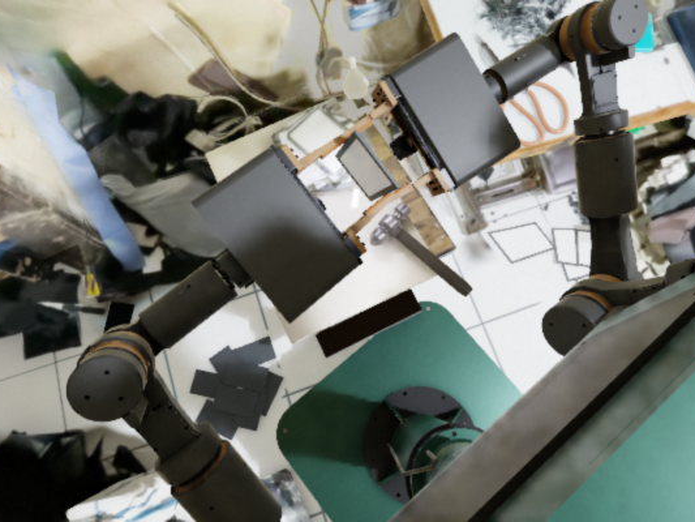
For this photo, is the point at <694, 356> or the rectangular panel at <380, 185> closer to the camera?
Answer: The point at <694, 356>
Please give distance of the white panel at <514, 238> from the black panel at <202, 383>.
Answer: 999 millimetres
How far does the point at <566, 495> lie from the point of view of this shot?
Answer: 135 millimetres
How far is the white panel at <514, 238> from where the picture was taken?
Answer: 1418 millimetres
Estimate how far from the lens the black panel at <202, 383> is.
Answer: 1331 millimetres
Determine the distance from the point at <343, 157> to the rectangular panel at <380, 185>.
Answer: 65 millimetres
